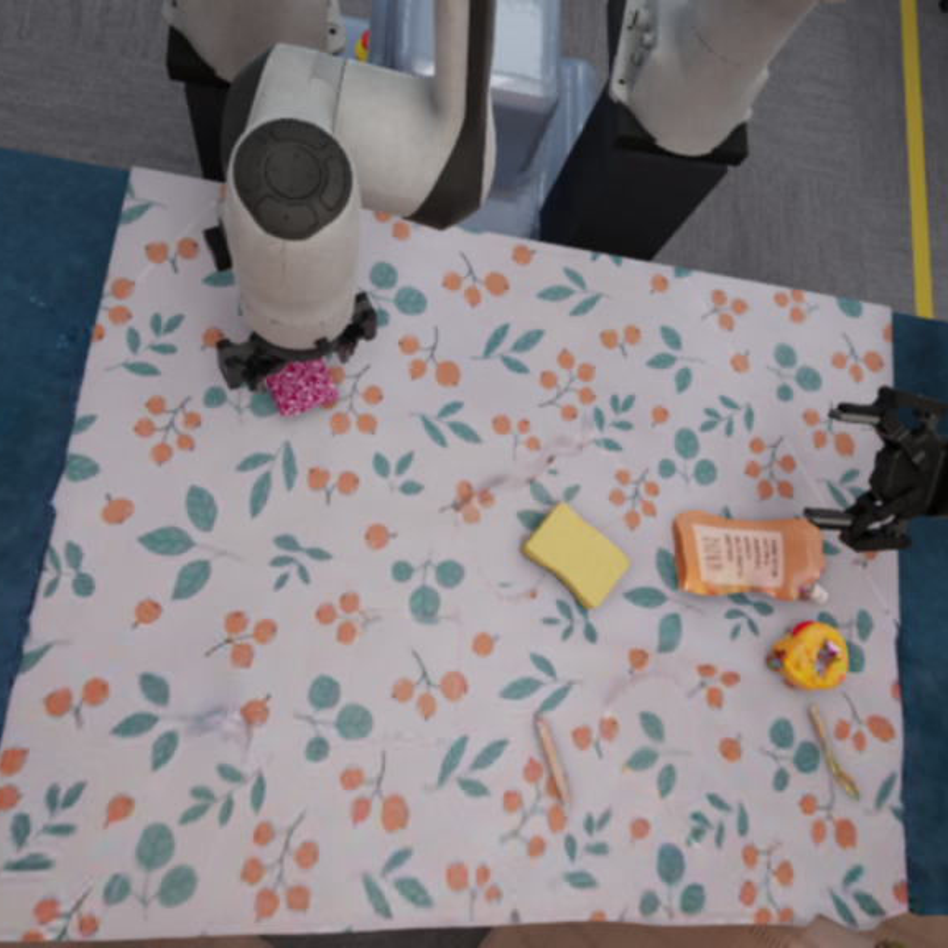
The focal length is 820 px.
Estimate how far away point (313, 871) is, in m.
0.746
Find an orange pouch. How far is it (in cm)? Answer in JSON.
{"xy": [776, 555], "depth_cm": 91.4}
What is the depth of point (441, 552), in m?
0.838
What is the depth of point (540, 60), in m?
0.985
